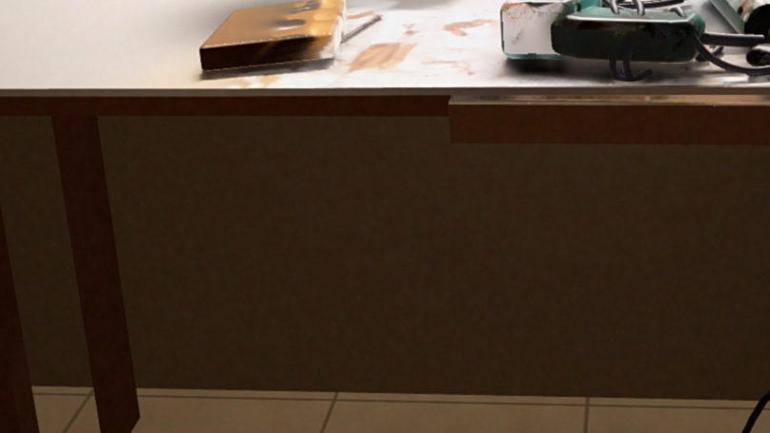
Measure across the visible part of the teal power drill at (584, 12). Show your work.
Actual size ≈ 19.4 cm
Endpoints: (500, 10), (701, 16)
Apparent size = √((701 - 500)² + (16 - 10)²) = 201 px
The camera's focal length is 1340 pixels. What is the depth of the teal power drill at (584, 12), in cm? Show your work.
Distance from the camera = focal length × actual size / apparent size = 1340 × 19.4 / 201 = 129.3 cm
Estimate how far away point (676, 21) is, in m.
1.273
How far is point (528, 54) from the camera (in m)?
1.320
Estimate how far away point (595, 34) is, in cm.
128.3
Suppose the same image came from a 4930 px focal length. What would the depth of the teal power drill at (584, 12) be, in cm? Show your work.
Distance from the camera = focal length × actual size / apparent size = 4930 × 19.4 / 201 = 475.8 cm
